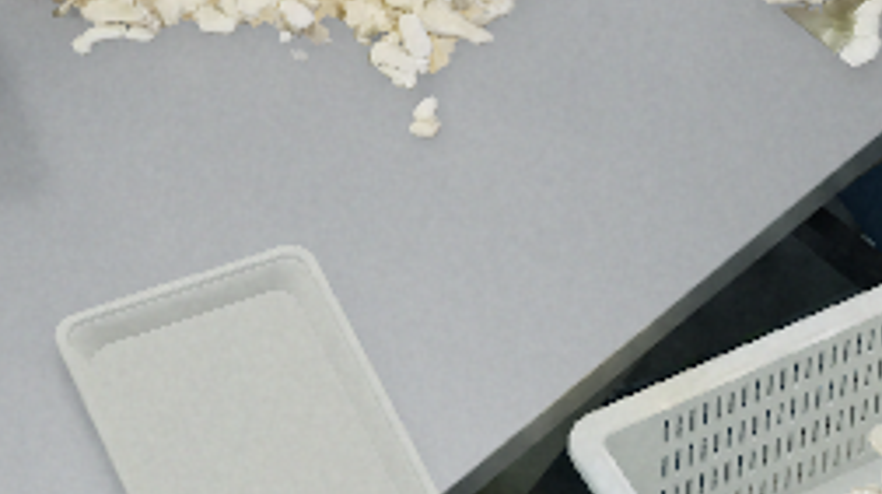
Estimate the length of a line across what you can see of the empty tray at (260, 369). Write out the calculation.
True span ≈ 20.7 cm
Edges: (123, 480), (370, 364)
Span in the image = sqrt((370 - 123)^2 + (480 - 364)^2) = 273 px
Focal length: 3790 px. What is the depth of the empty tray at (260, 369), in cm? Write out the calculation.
Distance = focal length * true span / span in the image = 3790 * 20.7 / 273 = 287.4 cm
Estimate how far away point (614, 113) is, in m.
3.06
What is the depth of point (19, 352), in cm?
284.5
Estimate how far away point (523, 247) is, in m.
2.96
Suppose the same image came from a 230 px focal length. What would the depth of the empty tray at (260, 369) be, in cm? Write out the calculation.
Distance = focal length * true span / span in the image = 230 * 20.7 / 273 = 17.4 cm
